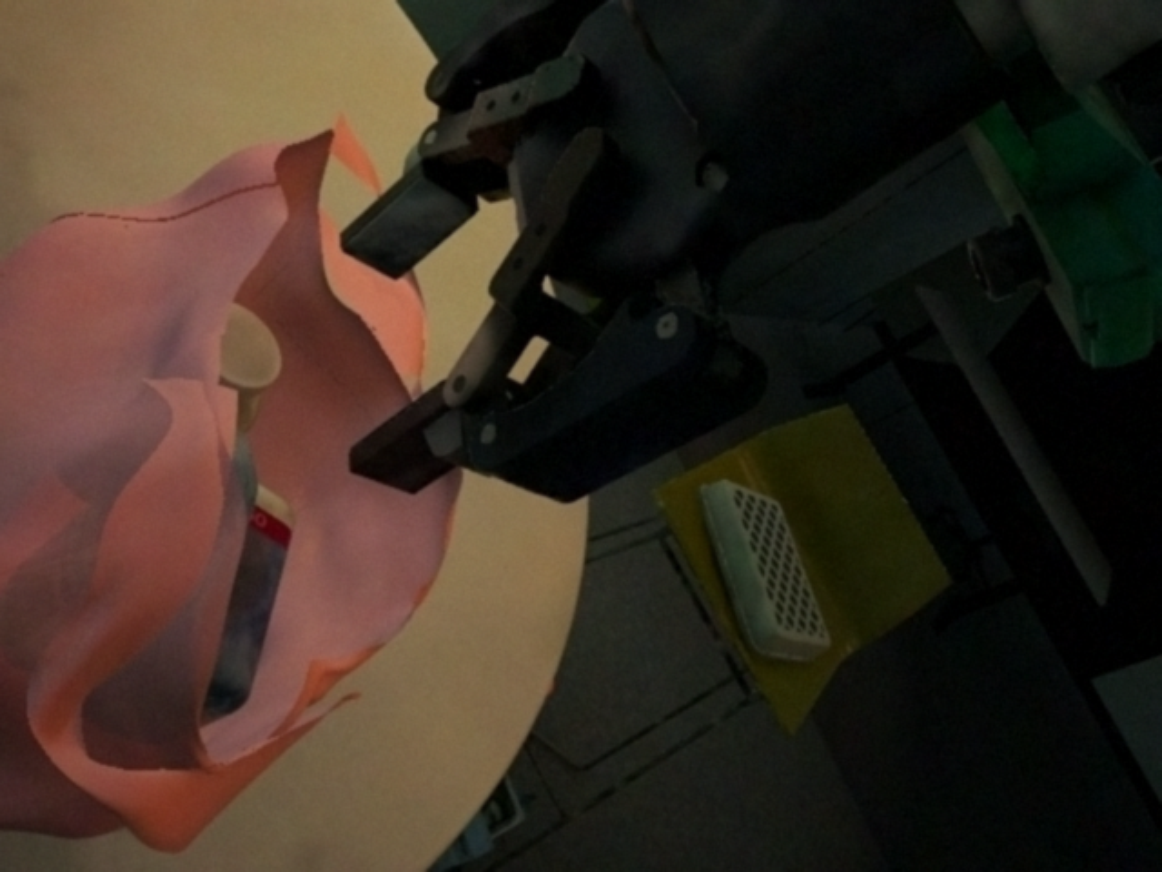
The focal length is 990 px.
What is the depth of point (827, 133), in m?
0.19
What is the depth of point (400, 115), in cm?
76.7
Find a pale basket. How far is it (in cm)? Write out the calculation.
Location: (783, 600)
Endpoints: (728, 481), (796, 662)
Span in pixels = √((796 - 728)² + (662 - 481)²) = 193 px
Actual span ≈ 31.2 cm
Depth = focal length · actual span / span in pixels = 990 · 31.2 / 193 = 160.0 cm
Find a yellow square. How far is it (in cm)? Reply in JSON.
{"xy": [854, 496], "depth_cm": 178.9}
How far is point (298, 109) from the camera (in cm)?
66.3
